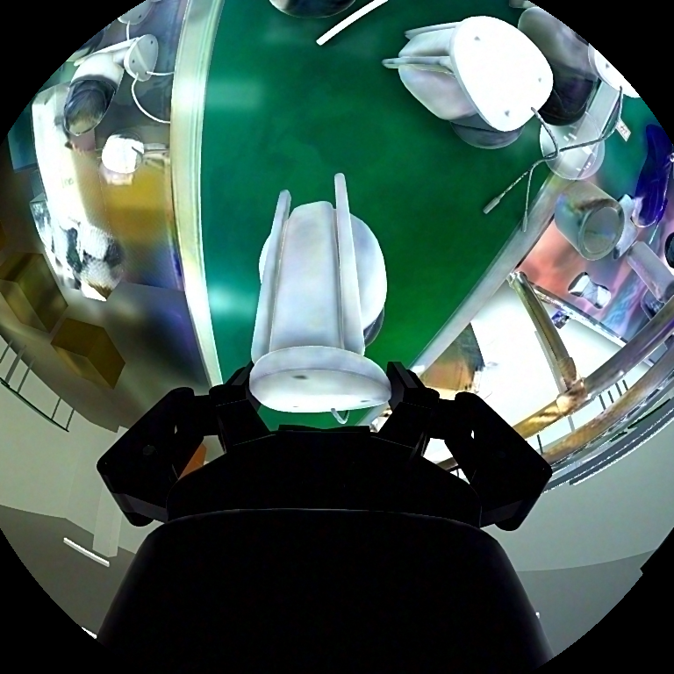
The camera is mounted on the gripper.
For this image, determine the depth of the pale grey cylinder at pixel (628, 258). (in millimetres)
270mm

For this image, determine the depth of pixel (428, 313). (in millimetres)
444mm

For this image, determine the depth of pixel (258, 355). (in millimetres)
114mm

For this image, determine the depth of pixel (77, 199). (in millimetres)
273mm

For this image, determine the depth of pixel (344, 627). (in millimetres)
12mm

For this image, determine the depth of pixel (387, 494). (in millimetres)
54mm

